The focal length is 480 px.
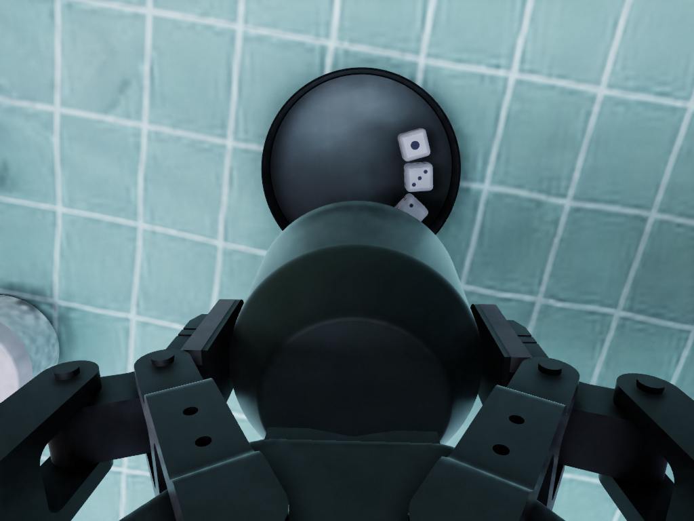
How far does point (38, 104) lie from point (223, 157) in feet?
0.277

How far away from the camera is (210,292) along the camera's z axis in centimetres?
23.4

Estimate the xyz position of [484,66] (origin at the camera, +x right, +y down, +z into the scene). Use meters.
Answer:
(0.058, -0.082, 0.202)

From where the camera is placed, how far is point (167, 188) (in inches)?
8.70

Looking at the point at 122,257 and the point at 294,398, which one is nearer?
the point at 294,398

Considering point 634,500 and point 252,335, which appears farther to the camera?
point 252,335

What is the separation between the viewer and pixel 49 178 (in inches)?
8.72

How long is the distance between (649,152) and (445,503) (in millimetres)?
207

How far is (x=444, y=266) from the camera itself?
13.7 centimetres

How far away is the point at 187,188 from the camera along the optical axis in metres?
0.221

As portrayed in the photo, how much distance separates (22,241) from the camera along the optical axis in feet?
0.756

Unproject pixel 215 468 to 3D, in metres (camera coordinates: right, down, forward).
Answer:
(-0.018, 0.028, 0.065)

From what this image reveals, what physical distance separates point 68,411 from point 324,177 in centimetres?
14.5

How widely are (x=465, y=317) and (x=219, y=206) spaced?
0.140m

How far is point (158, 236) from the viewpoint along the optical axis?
22.7 cm

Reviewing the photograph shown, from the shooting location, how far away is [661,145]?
208 millimetres

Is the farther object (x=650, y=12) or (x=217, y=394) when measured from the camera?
(x=650, y=12)
